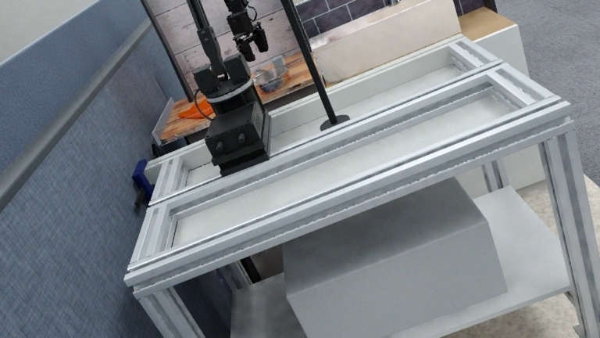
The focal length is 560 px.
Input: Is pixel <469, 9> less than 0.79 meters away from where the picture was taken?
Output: No
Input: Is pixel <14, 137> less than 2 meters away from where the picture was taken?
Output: Yes
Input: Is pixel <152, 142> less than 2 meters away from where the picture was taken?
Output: Yes
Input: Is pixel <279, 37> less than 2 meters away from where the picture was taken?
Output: Yes
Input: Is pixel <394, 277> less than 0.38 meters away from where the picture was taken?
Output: No
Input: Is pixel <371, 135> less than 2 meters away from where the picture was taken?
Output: Yes
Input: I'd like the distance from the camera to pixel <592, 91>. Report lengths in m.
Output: 1.79 meters
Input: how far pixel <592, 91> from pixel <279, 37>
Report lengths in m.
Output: 1.04 meters
